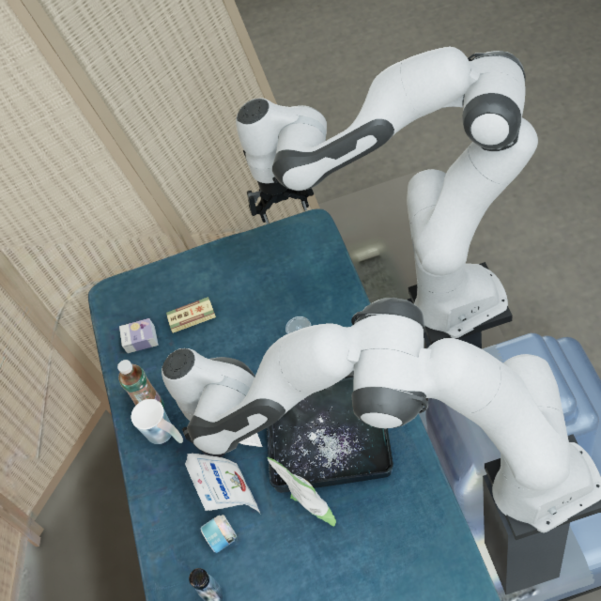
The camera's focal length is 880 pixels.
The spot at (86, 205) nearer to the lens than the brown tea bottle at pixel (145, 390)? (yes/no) No
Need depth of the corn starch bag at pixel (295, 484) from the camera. 1.84 metres
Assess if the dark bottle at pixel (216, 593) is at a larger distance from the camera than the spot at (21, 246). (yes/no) No
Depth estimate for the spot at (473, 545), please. 1.84 metres
